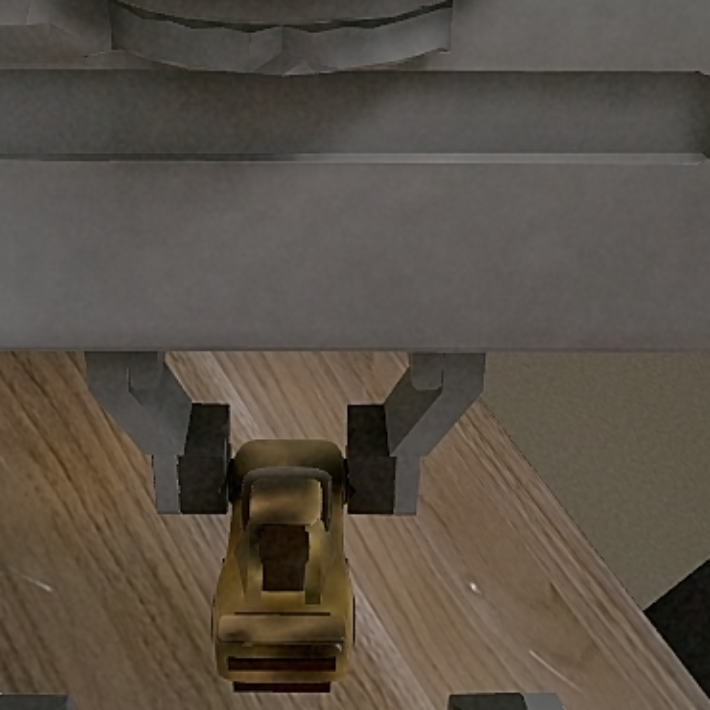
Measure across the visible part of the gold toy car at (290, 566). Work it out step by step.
Real span ≈ 2.3 cm
Endpoints: (222, 566), (348, 566)
Apparent span = 348 - 222 = 126 px
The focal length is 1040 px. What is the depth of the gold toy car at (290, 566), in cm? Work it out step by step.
Distance = focal length * real span / apparent span = 1040 * 2.3 / 126 = 19.0 cm
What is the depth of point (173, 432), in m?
0.209
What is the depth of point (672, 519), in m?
1.651
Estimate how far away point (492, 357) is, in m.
1.762
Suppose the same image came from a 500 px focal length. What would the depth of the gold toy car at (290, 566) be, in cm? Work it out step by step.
Distance = focal length * real span / apparent span = 500 * 2.3 / 126 = 9.1 cm
